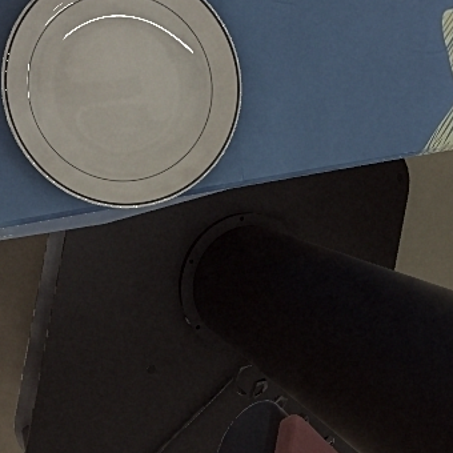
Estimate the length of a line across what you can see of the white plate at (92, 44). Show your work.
Physical size: about 17.2 cm
Opposite edges: (1, 84), (240, 84)
Size in pixels = 240 - 1 = 239 px
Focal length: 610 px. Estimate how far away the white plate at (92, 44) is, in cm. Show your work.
Depth = focal length * physical size / size in pixels = 610 * 17.2 / 239 = 43.9 cm
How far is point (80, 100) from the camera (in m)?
0.441
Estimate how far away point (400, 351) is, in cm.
46.8
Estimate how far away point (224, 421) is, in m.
0.895
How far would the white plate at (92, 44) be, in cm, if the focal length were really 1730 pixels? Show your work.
Depth = focal length * physical size / size in pixels = 1730 * 17.2 / 239 = 124.5 cm
